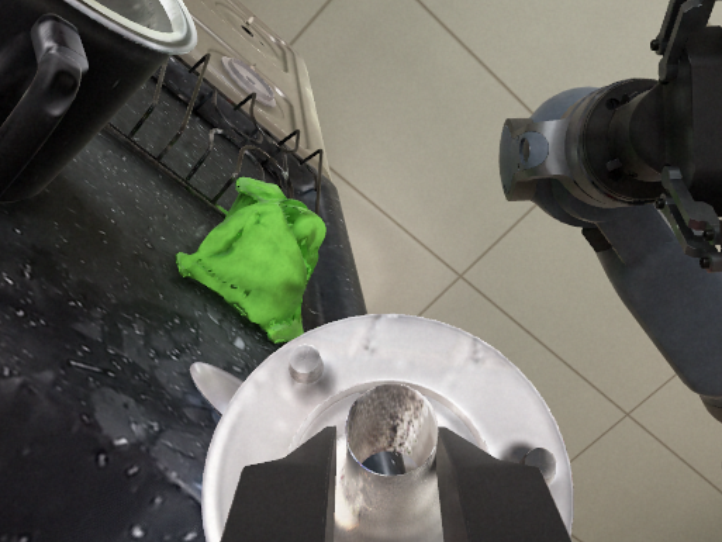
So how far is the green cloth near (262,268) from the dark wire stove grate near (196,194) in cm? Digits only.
12.4
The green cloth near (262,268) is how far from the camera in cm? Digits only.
57.5
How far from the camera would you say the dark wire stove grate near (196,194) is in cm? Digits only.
66.8
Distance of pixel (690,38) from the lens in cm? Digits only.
42.1
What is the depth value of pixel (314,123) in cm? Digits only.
110.1
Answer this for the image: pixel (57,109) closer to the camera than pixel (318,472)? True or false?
False
